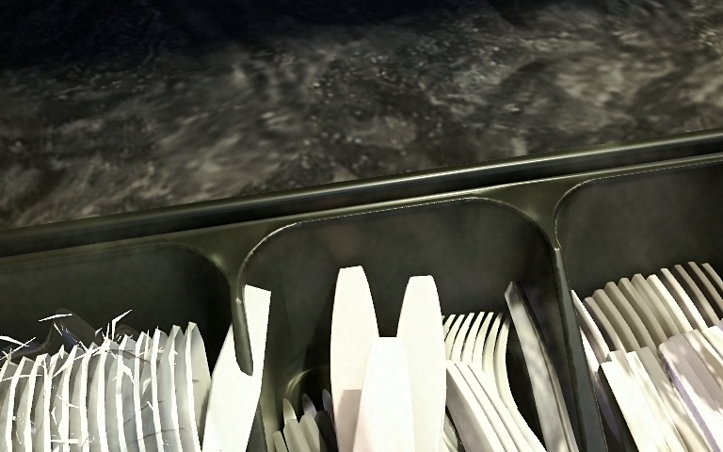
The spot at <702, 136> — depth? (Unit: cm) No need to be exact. approx. 24 centimeters
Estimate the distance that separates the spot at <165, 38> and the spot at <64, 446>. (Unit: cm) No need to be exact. approx. 25 centimeters
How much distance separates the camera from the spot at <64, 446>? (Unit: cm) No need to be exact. approx. 19 centimeters
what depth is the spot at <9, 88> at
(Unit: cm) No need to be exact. approx. 37 centimeters
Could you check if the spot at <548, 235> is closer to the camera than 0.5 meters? yes
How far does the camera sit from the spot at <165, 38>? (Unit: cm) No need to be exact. approx. 40 centimeters
